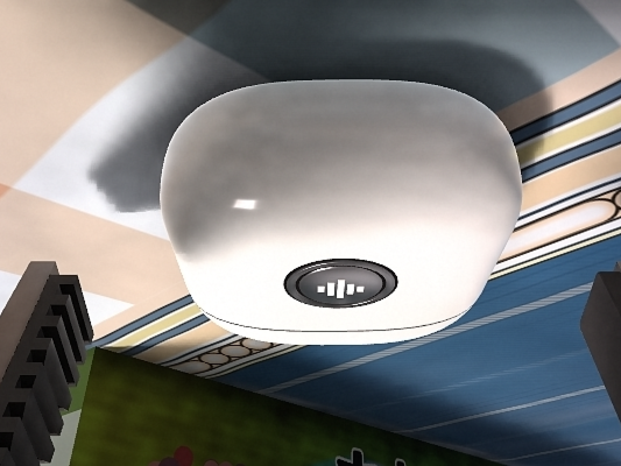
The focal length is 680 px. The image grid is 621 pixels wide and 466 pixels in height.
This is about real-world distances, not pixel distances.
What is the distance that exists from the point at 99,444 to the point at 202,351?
0.032m

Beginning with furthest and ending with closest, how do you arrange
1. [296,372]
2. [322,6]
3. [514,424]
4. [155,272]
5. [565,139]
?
[514,424] > [296,372] > [155,272] > [565,139] > [322,6]

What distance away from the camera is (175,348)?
0.171m

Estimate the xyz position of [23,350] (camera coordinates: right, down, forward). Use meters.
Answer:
(-0.035, 0.014, 0.084)

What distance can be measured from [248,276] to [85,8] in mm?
38

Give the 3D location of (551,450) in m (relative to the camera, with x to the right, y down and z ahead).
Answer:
(0.097, 0.087, 0.273)

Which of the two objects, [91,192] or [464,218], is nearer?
[464,218]

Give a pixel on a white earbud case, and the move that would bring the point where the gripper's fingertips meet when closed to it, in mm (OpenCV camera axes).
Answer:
(345, 259), offset (1, -6, -16)

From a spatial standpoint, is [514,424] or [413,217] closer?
[413,217]

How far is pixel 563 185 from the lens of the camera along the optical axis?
0.352 ft

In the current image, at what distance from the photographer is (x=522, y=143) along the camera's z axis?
0.098 meters

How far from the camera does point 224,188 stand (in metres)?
0.077

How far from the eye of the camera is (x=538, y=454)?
0.280 m

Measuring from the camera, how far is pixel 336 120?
0.247 ft

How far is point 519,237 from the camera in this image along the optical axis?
0.121 meters

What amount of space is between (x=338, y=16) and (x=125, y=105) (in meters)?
0.031

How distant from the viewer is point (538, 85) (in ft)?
0.285
